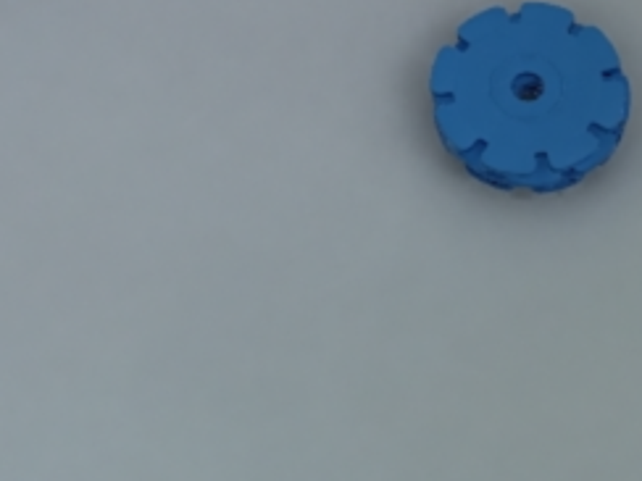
<question>If I'm looking through this camera, how far away is pixel (377, 177)? Round it. Reply in plain English.</question>
<answer>The estimated depth of pixel (377, 177) from the camera is 101 cm.</answer>
<question>If I'm looking through this camera, how far away is the blue notched disc located at (580, 88)? Round it. Reply in plain English.</question>
<answer>The estimated depth of the blue notched disc located at (580, 88) from the camera is 100 cm.</answer>
<question>If I'm looking through this camera, how far away is pixel (338, 382)? Round it. Reply in plain English.</question>
<answer>The estimated depth of pixel (338, 382) from the camera is 99 cm.</answer>
<question>If I'm looking through this camera, how far away is pixel (114, 395)? Round it. Reply in plain English.</question>
<answer>The estimated depth of pixel (114, 395) from the camera is 99 cm.</answer>
<question>If I'm looking through this camera, how far away is pixel (111, 211)? Round it. Reply in plain English.</question>
<answer>The estimated depth of pixel (111, 211) from the camera is 100 cm.</answer>
<question>If I'm looking through this camera, how far away is pixel (169, 272)? Round it. Reply in plain English.</question>
<answer>The estimated depth of pixel (169, 272) from the camera is 100 cm.</answer>
<question>What is the true 3D distance from pixel (443, 290) to the blue notched disc located at (580, 88)? Round it. Reply in plain English.</question>
<answer>Between pixel (443, 290) and the blue notched disc located at (580, 88), the distance is 4 cm.</answer>
